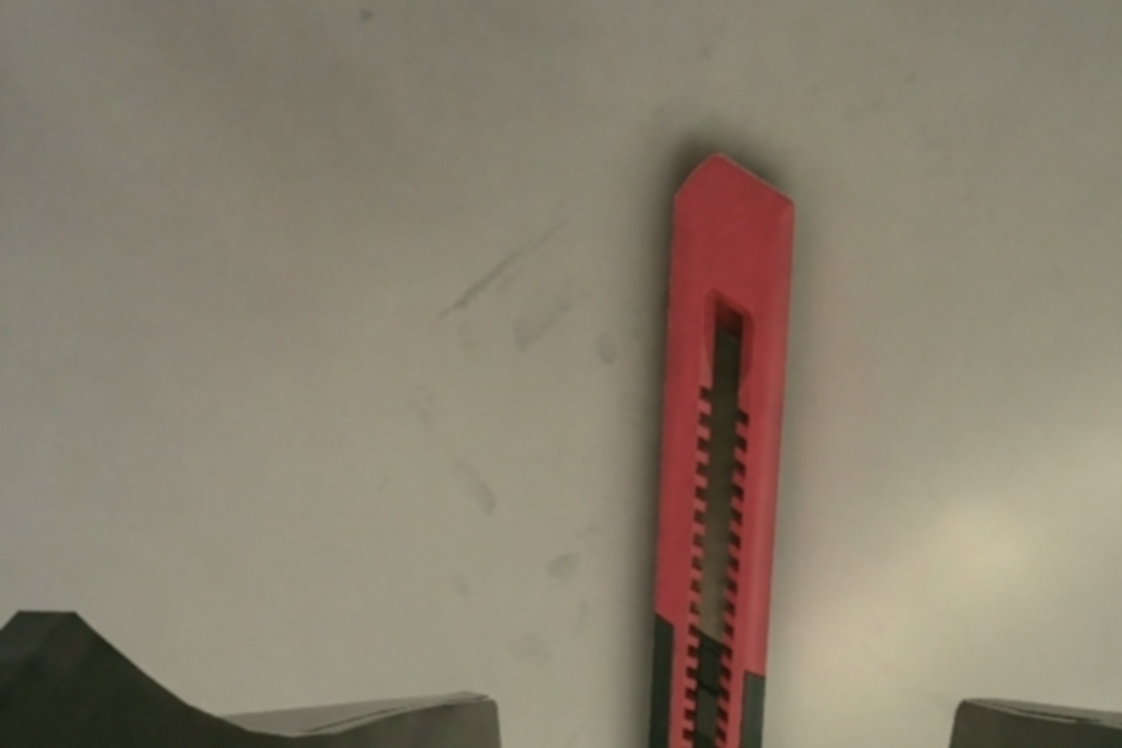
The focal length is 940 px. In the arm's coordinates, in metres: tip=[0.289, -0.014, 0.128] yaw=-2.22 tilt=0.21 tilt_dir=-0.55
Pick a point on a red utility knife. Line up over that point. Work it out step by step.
Red utility knife: pixel (727, 215)
Going straight down, the gripper lands at: (721, 461)
Offset right in the picture ≈ 0.000 m
Offset up in the picture ≈ 0.048 m
Picture right, in the arm's axes = (cos(yaw), sin(yaw)) = (cos(-2.22), sin(-2.22)) = (-0.605, -0.797)
Picture up, in the arm's axes = (-sin(yaw), cos(yaw)) = (0.797, -0.605)
Move = offset right × picture right + offset up × picture up = 0.000 × (-0.605, -0.797) + 0.048 × (0.797, -0.605) = (0.038, -0.029) m
New position = tip + move = (0.289, -0.014) + (0.038, -0.029) = (0.327, -0.043) m
Distance to move = √(0.038² + (-0.029)²) = 0.048 m
Lined up to begin with (within 0.02 m)? 0.048 ≥ 0.02, so no
